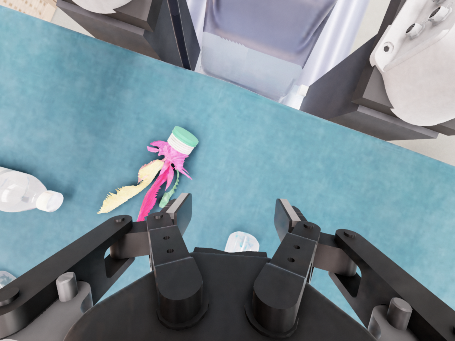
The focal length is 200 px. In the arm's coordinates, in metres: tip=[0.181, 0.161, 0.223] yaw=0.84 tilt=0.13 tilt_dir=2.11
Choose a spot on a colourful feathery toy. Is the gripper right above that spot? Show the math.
Colourful feathery toy: pixel (174, 151)
Going straight down, the gripper lands at: (230, 175)
Error right in the picture ≈ -0.087 m
Error up in the picture ≈ 0.037 m
Picture right, in the arm's axes = (cos(yaw), sin(yaw)) = (cos(0.84), sin(0.84)) = (0.667, 0.745)
Picture up, in the arm's axes = (-sin(yaw), cos(yaw)) = (-0.745, 0.667)
Move = error right × picture right + error up × picture up = -0.087 × (0.667, 0.745) + 0.037 × (-0.745, 0.667) = (-0.086, -0.040) m
Target = tip + move = (0.181, 0.161) + (-0.086, -0.040) = (0.095, 0.121) m
Distance to move = √((-0.086)² + (-0.040)²) = 0.095 m
Lined up (within 0.02 m)? 0.095 ≥ 0.02, so no
